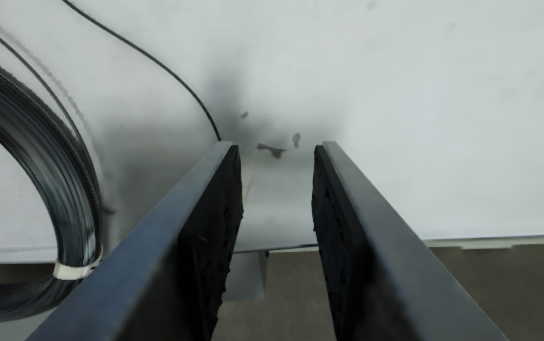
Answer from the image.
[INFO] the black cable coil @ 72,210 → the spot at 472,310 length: 10 in
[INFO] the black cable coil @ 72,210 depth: 8 in
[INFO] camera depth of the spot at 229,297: 34 in
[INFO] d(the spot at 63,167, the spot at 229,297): 30 in
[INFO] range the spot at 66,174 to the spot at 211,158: 8 in
